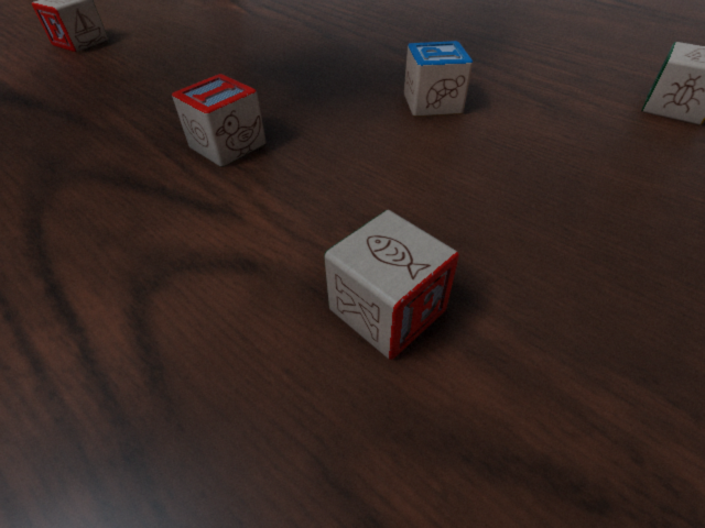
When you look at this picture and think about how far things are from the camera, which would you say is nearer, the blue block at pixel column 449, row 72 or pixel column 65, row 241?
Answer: pixel column 65, row 241
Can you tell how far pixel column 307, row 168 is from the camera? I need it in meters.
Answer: approx. 0.22 metres
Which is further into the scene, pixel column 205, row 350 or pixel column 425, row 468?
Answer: pixel column 205, row 350
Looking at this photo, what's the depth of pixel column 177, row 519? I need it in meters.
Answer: approx. 0.11 metres
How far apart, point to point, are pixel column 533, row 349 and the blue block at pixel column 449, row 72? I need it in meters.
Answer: approx. 0.16 metres
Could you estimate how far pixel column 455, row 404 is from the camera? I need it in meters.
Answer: approx. 0.13 metres
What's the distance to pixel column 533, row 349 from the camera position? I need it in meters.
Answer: approx. 0.14 metres
